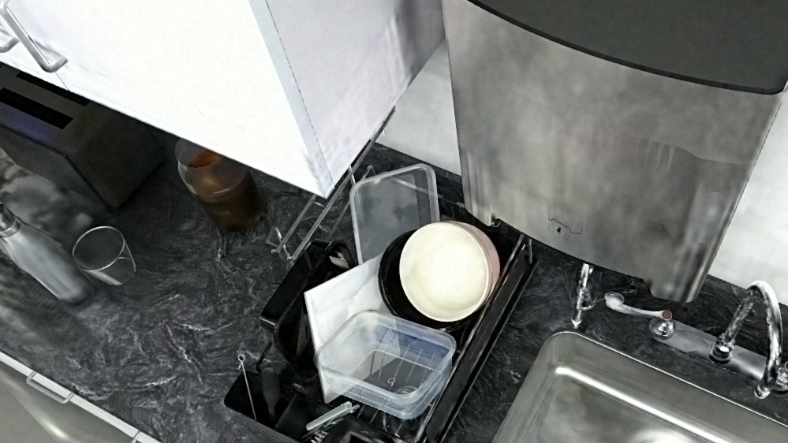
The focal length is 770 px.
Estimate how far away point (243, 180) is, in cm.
134.2
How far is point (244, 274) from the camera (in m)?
1.382
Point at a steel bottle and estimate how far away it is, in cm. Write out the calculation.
Location: (35, 247)
Endpoints: (23, 269), (50, 236)
Size in the image = √((50 − 23)² + (269 − 236)²) = 43 px
True size ≈ 6.6 cm
Distance = focal length × true size / size in the image = 770 × 6.6 / 43 = 118.2 cm
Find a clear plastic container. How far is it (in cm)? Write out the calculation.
Location: (367, 351)
Endpoints: (366, 404), (400, 317)
Size in the image = √((400 − 366)² + (404 − 317)²) = 93 px
True size ≈ 14.0 cm
Distance = focal length × true size / size in the image = 770 × 14.0 / 93 = 115.9 cm
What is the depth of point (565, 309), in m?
1.321
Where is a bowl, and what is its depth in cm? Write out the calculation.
Location: (429, 269)
Endpoints: (445, 222), (445, 321)
Size in the image = 321 − 222 = 99 px
True size ≈ 15.0 cm
Distance = focal length × true size / size in the image = 770 × 15.0 / 99 = 116.7 cm
